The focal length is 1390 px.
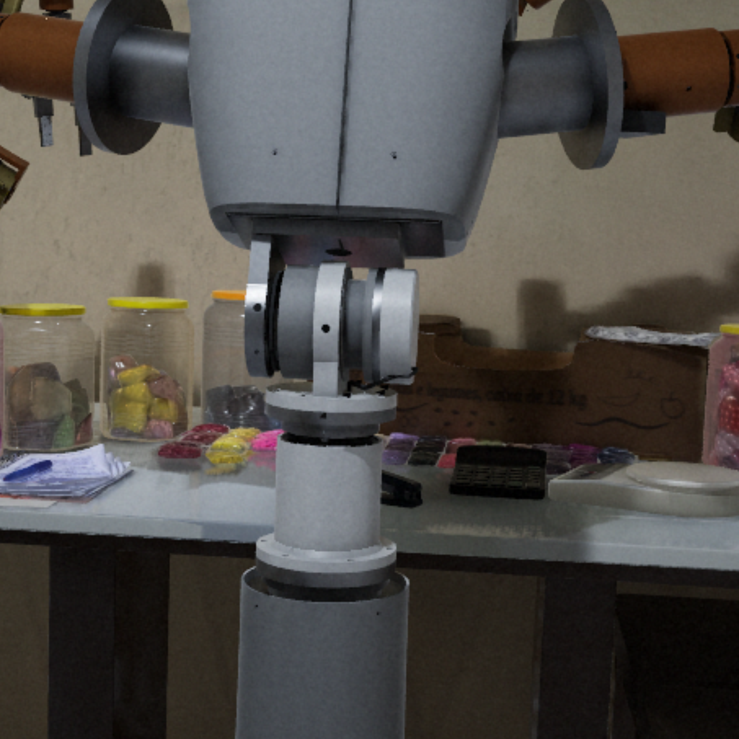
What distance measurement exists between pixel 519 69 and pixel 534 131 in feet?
0.213

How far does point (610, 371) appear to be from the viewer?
1.996 m

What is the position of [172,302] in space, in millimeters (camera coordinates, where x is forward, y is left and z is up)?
(2002, 285, 96)

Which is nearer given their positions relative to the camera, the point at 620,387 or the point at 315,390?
the point at 315,390

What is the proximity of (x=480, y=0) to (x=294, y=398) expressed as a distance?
0.401 meters

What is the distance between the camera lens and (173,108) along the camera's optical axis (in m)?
1.334

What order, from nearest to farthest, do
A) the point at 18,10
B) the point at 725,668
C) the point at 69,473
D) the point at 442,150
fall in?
the point at 442,150
the point at 18,10
the point at 69,473
the point at 725,668

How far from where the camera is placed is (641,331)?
1.994 meters

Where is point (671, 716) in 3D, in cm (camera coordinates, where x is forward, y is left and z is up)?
(178.1, -38.8, -44.7)

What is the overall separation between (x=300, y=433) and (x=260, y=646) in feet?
0.663

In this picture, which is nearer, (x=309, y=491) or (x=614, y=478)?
(x=309, y=491)

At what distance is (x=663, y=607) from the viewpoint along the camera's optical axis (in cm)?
229.2

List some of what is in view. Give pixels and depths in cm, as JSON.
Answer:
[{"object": "black calculator", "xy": [504, 478], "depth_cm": 172.5}, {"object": "black stapler", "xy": [407, 496], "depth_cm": 162.2}, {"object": "white kitchen scale", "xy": [664, 482], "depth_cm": 163.4}, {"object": "spiral notebook", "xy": [90, 470], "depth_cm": 169.4}]

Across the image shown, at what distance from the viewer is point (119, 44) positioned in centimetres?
134.4

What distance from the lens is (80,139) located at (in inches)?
71.34

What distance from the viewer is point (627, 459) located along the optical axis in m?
1.914

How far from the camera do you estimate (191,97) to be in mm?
1300

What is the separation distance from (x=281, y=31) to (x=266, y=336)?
0.280m
